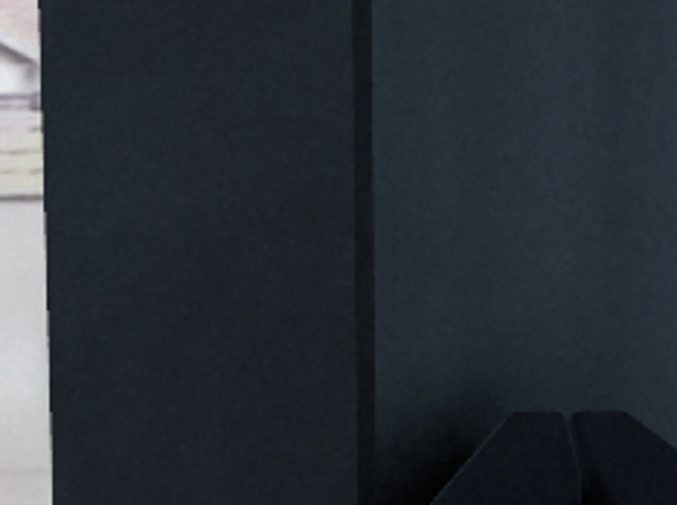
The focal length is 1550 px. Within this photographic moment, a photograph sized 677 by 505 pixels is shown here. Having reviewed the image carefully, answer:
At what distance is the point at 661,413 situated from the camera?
0.452ft

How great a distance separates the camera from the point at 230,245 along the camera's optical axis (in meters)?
0.109

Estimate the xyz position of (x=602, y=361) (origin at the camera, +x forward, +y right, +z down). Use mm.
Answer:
(129, 22, 9)

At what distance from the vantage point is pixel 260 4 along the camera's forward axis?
107 mm

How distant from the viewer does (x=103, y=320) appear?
118mm

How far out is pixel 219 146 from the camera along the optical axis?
0.359ft

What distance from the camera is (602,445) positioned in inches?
4.01

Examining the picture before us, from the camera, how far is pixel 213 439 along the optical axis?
0.366 ft

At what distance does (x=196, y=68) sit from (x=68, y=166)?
1.5 centimetres

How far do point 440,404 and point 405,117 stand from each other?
21 mm

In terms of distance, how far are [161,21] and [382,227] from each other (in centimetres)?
2.3

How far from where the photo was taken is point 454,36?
110 mm

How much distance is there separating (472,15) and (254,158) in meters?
0.019

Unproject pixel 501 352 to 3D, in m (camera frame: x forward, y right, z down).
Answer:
(0.116, 0.012, 0.008)

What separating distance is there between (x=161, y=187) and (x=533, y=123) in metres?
0.029

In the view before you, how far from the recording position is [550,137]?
12.1 centimetres

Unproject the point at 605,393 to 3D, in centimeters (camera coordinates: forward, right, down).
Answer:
(12.9, 2.2, 1.2)
